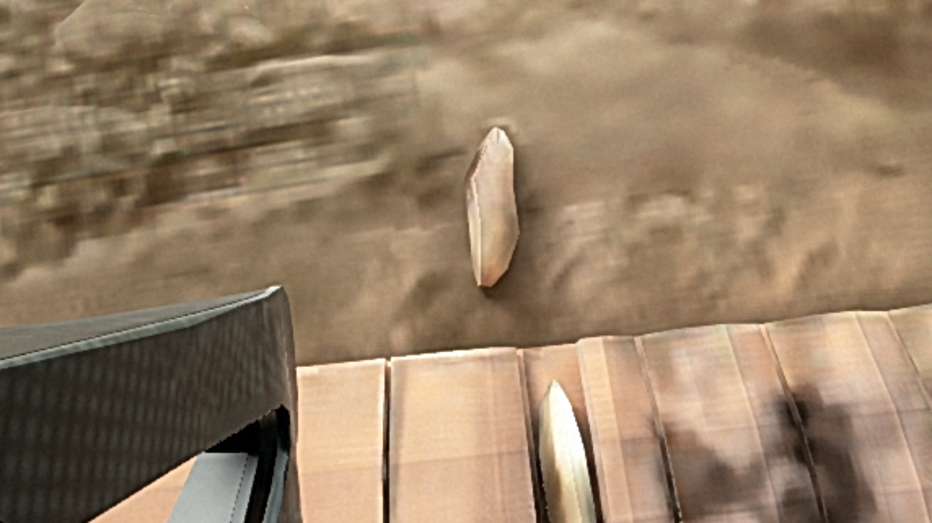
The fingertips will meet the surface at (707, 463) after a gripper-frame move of 1.3 centimetres to the right, 4.1 centimetres down and 4.5 centimetres forward.
